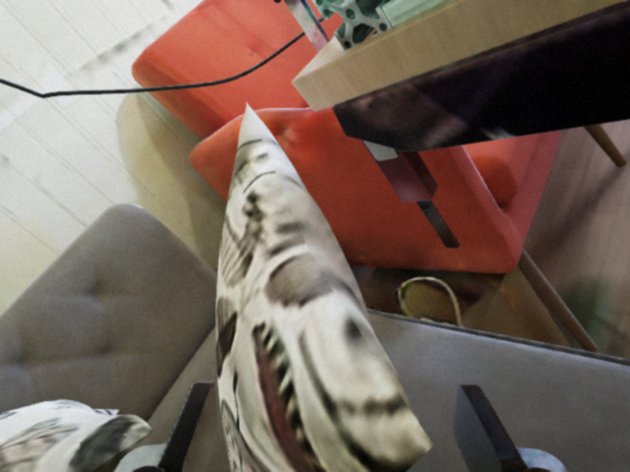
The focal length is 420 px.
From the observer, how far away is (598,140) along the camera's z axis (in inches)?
41.96

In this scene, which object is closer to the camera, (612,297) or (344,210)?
(344,210)

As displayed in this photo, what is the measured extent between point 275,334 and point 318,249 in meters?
0.056

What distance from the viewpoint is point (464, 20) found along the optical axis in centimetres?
20.1

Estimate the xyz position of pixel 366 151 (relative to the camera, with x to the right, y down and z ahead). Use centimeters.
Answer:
(7.6, -12.4, 61.9)

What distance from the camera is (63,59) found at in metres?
0.952

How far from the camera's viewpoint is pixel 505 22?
0.192 m

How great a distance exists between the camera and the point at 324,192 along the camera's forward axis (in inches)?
29.57

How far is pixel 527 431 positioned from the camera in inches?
14.61

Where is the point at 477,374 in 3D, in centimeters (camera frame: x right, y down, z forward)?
(17.0, 14.5, 44.0)

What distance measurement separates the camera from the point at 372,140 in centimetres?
30.6

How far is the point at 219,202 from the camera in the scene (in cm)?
119.8

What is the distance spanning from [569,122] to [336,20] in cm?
104.7

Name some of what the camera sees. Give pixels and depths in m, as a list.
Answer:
- patterned pillow [339, 400]: 0.138 m

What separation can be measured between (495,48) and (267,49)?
86.9cm

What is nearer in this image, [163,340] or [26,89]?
[26,89]

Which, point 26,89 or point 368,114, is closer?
point 368,114

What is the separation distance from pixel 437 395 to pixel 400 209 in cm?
31.6
